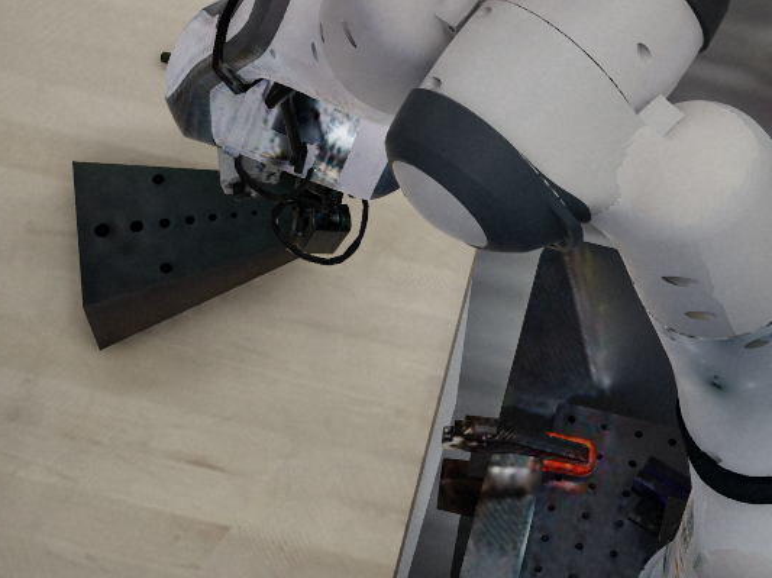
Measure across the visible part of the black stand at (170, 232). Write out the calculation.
Real span ≈ 11.8 cm
Opposite edges: (143, 165), (199, 304)
Span in the image = √((199 - 143)² + (304 - 165)²) = 150 px
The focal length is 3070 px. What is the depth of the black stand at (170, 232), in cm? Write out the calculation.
Distance = focal length · real span / span in the image = 3070 · 11.8 / 150 = 241.5 cm
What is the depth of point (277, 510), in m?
2.29
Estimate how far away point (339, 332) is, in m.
2.36
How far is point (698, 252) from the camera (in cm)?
163.8
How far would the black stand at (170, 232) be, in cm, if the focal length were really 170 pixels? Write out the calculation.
Distance = focal length · real span / span in the image = 170 · 11.8 / 150 = 13.4 cm
